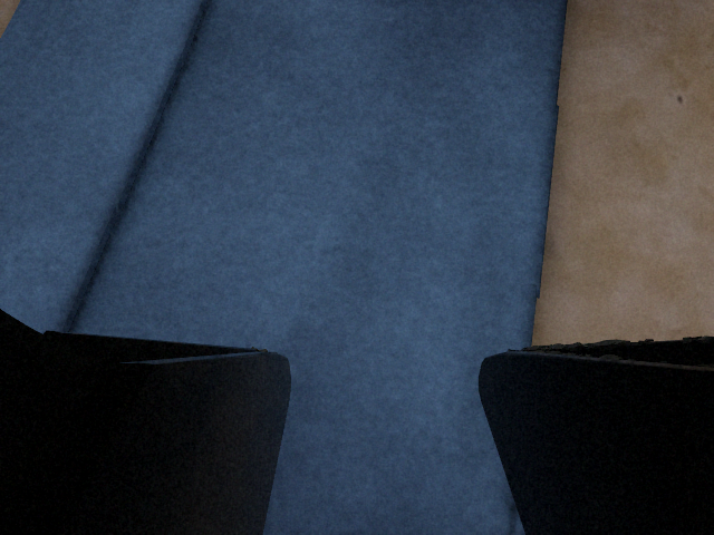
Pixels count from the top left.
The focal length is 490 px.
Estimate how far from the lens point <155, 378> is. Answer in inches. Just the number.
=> 1.7
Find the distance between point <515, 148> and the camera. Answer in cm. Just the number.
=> 19.9
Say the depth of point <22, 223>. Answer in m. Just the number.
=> 0.192
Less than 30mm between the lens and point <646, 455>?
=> nope
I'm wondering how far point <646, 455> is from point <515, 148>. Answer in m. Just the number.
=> 0.166
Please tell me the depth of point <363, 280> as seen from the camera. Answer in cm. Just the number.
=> 18.5
